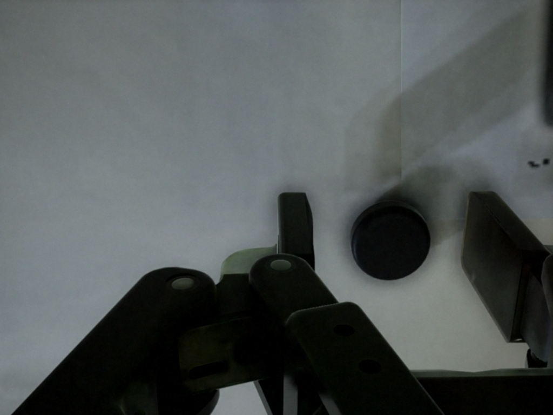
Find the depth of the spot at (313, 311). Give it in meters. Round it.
0.10 m
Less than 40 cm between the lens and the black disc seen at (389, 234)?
yes
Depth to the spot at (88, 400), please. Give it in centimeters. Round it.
9 cm
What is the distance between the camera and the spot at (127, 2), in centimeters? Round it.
16 cm
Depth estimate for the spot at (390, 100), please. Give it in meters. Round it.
0.17 m
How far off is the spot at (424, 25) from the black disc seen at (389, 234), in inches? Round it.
2 in
